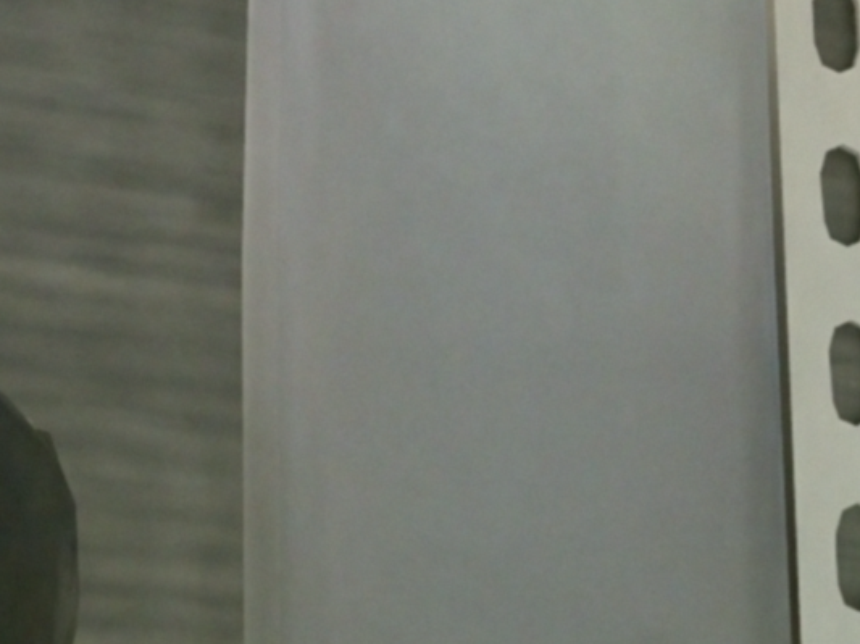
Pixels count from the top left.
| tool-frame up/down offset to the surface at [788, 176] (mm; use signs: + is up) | -37 |
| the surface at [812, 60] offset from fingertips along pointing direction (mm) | 100 |
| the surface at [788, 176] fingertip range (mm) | 102 |
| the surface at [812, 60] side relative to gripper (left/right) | right |
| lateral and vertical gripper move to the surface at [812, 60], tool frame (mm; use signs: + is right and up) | [27, -28] |
